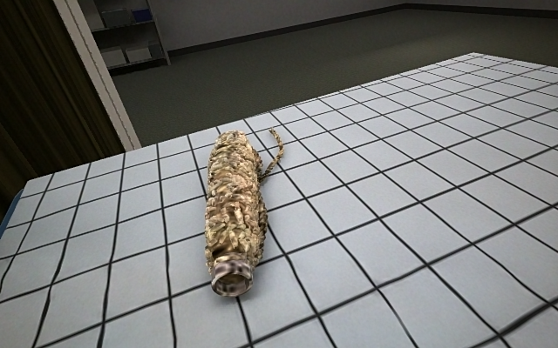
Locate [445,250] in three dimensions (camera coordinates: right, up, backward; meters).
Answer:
(0.107, -0.049, -0.188)

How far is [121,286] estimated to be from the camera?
192 mm

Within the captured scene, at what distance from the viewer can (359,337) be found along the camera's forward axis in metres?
0.15

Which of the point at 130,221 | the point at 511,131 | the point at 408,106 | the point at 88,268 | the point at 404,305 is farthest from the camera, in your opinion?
the point at 408,106

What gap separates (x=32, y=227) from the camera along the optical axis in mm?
253

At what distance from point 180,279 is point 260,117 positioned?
0.25 metres

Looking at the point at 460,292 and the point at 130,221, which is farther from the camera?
the point at 130,221

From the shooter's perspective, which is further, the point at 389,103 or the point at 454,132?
the point at 389,103

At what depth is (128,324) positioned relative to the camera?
0.17 meters

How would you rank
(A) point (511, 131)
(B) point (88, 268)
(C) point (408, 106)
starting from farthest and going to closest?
(C) point (408, 106) > (A) point (511, 131) > (B) point (88, 268)

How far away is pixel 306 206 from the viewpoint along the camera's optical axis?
9.29 inches

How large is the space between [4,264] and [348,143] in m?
0.31

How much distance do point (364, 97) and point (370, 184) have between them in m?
0.20

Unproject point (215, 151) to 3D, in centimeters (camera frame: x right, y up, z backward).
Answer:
(-5.6, 2.0, -26.0)

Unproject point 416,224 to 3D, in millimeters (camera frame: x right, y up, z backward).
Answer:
(98, -36, -208)

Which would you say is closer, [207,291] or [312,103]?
[207,291]

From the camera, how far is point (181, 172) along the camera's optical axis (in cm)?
29.8

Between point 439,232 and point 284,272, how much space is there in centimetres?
10.9

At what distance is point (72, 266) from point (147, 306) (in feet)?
0.26

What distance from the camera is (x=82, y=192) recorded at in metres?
0.29

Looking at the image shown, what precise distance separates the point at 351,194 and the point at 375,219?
0.03 metres

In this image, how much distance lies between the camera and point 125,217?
25.0 centimetres

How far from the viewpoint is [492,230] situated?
0.20 metres
